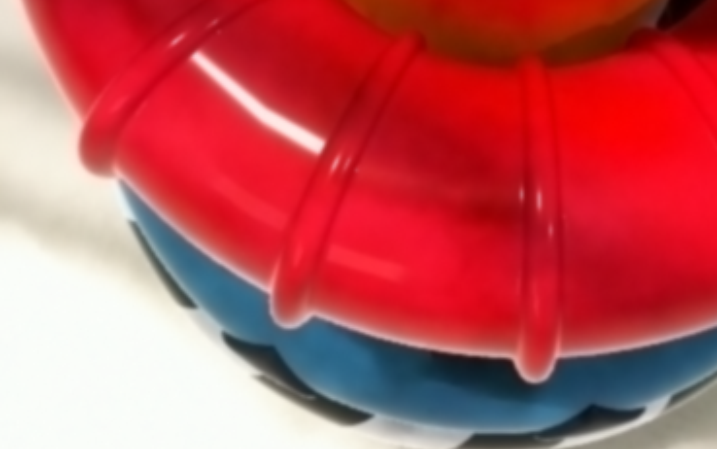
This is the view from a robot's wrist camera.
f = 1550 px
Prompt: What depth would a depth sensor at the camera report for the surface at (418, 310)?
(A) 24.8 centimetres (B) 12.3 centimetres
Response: (B) 12.3 centimetres

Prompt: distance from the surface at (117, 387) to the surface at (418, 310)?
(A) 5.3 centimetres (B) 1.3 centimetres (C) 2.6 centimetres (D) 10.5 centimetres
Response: (D) 10.5 centimetres

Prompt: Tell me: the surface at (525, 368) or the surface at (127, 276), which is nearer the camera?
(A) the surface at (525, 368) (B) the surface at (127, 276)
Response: (A) the surface at (525, 368)

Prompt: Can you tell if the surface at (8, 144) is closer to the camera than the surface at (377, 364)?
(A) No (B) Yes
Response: (A) No

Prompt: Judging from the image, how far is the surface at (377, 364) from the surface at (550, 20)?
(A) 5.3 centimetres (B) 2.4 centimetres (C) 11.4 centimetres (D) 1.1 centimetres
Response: (A) 5.3 centimetres

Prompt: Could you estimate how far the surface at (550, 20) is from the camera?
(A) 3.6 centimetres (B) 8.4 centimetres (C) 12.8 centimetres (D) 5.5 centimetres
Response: (C) 12.8 centimetres

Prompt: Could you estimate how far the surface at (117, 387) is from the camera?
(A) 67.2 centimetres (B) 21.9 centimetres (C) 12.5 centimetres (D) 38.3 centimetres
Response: (B) 21.9 centimetres

